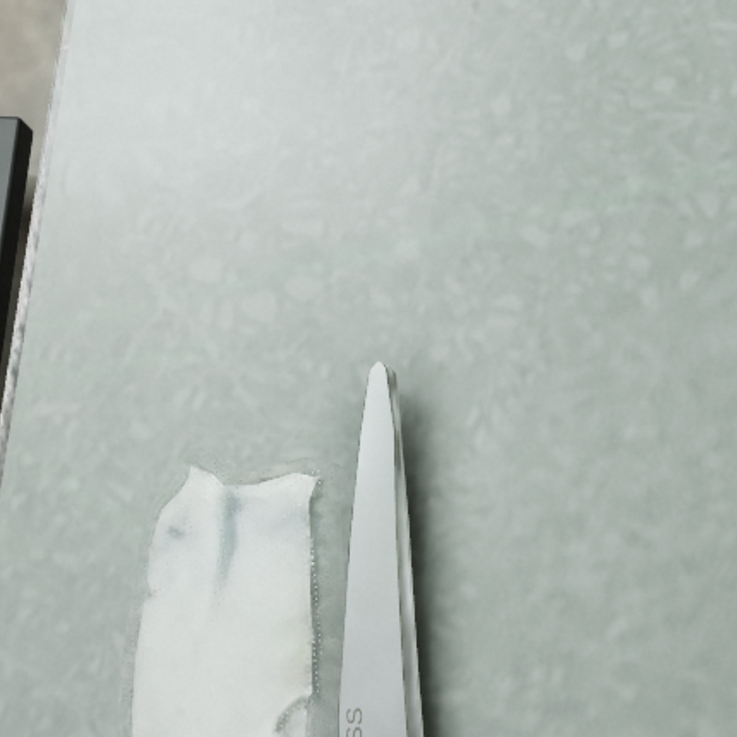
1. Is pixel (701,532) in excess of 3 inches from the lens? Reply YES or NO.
YES
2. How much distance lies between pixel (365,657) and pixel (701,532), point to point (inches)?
1.9 inches
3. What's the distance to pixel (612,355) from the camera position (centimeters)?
17.7 centimeters
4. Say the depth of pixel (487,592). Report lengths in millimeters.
172 millimeters
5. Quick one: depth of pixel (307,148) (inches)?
7.5 inches
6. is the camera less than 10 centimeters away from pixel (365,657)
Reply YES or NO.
NO
